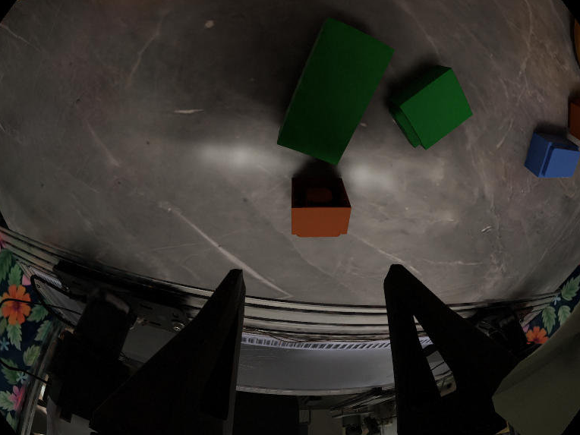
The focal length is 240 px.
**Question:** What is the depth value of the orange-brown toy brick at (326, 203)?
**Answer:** I'd estimate 133 mm.

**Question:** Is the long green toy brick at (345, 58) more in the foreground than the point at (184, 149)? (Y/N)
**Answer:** Y

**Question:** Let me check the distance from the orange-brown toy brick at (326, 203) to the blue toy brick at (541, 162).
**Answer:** Estimated: 180 mm.

